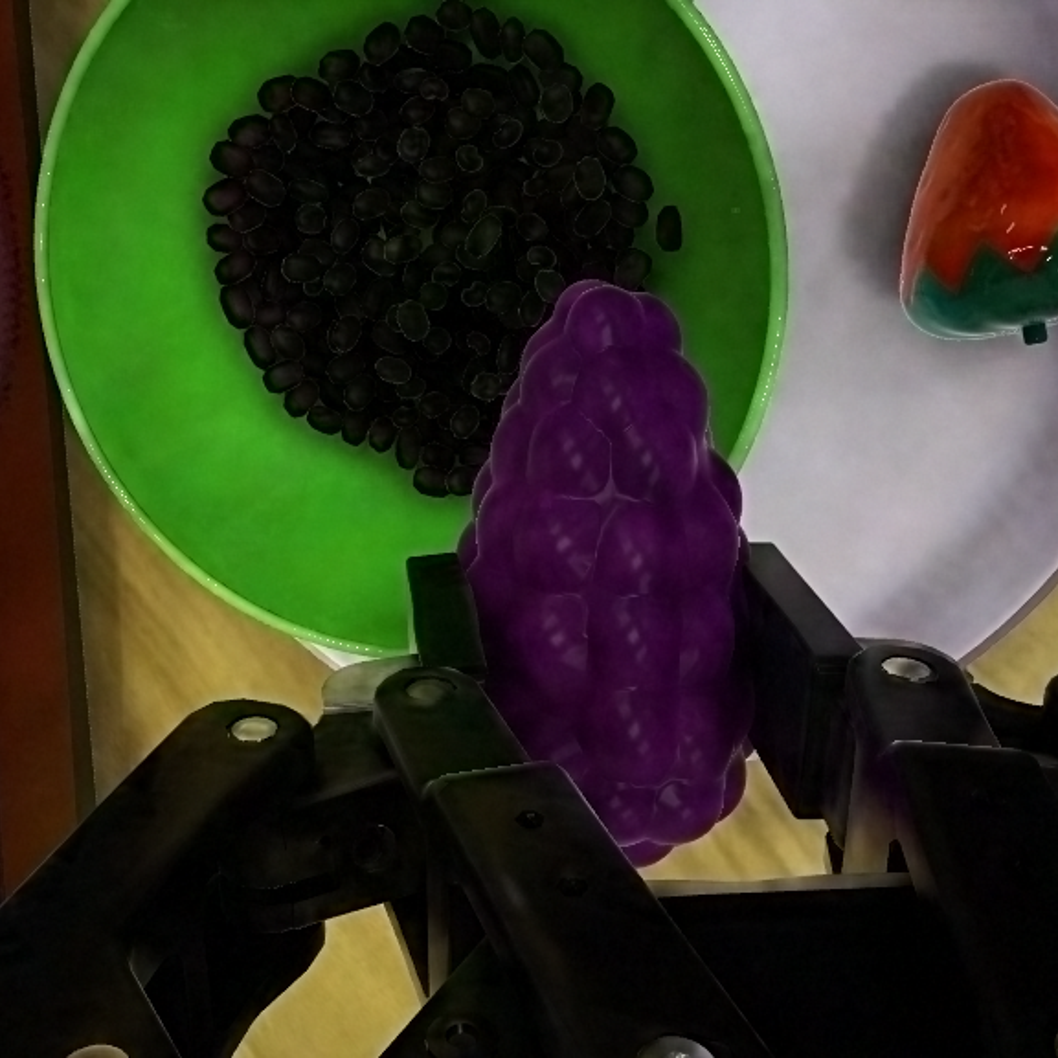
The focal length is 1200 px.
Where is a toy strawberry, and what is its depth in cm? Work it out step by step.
Position in the image: (1003, 228)
Edges: (992, 80), (992, 337)
Apparent size = 337 - 80 = 257 px
Actual size ≈ 5.2 cm
Depth = focal length × actual size / apparent size = 1200 × 5.2 / 257 = 24.3 cm
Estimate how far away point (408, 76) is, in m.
0.271
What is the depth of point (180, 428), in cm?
29.5
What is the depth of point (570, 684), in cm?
15.0
